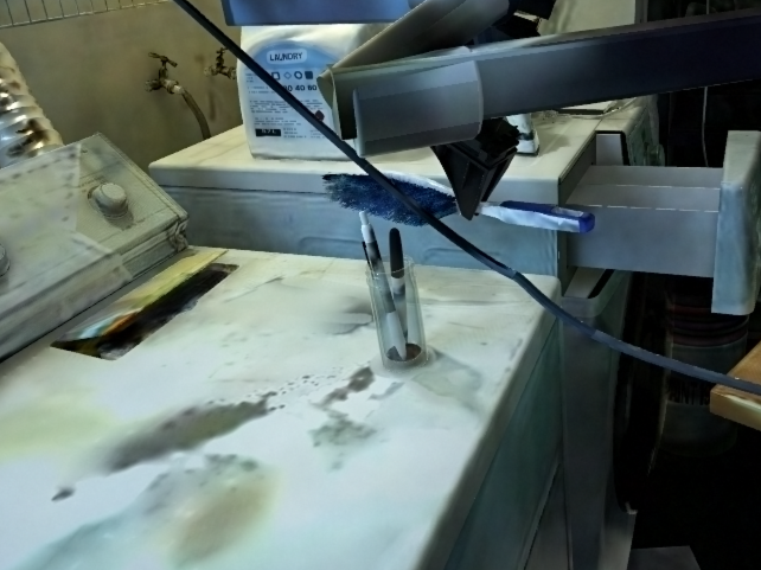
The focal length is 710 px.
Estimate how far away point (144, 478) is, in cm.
56.1
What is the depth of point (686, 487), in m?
1.76
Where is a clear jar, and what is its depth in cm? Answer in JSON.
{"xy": [401, 299], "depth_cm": 62.5}
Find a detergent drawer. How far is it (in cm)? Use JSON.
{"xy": [685, 239], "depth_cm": 83.9}
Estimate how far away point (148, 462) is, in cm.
57.8
